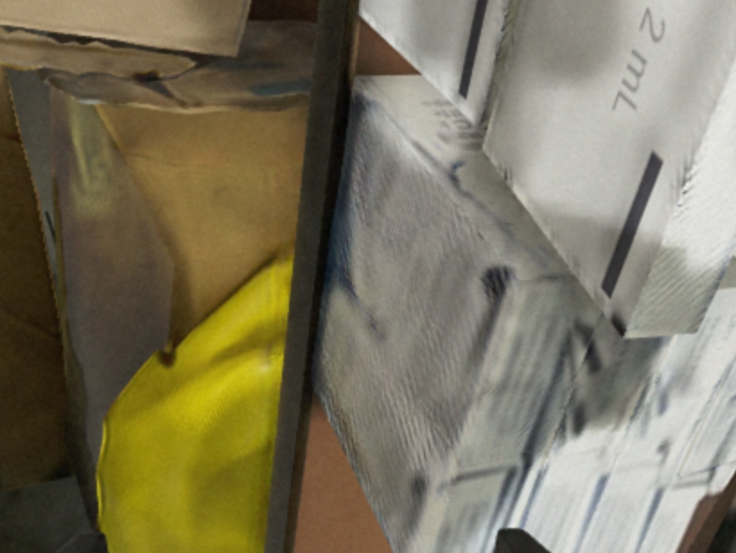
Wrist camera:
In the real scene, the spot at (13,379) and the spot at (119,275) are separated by 24 centimetres, point to point.
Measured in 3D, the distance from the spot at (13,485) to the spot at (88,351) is 24 centimetres.
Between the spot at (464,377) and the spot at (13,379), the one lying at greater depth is the spot at (13,379).
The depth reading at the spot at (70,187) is 65 centimetres.
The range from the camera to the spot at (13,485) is 84 centimetres.
